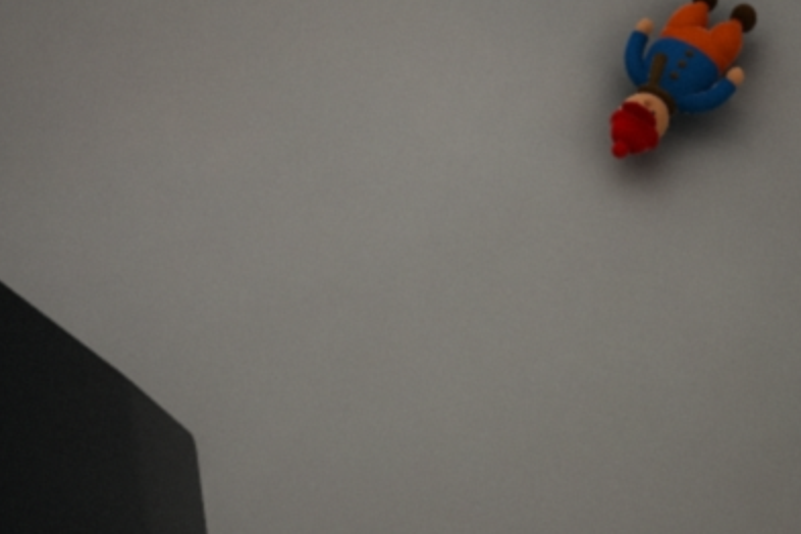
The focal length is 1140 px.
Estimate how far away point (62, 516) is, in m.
0.06
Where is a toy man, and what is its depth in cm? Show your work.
Location: (671, 76)
Endpoints: (643, 20), (702, 111)
Span in the image = √((702 − 643)² + (111 − 20)²) = 108 px
Physical span ≈ 2.2 cm
Depth = focal length × physical span ÷ span in the image = 1140 × 2.2 ÷ 108 = 23.2 cm
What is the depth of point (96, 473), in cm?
6.7
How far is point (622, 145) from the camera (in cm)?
21.4
